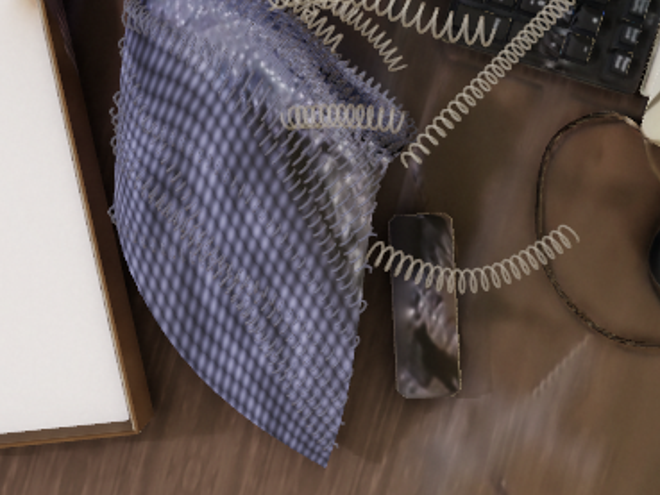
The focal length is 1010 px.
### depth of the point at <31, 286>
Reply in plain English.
About 62.6cm.

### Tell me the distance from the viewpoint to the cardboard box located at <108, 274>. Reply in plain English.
Depth: 62.5cm.

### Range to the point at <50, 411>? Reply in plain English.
Maybe 63.0cm.

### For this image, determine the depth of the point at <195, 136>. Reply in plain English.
That's 55.8cm.

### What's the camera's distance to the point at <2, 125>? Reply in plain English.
It's roughly 62.2cm from the lens.

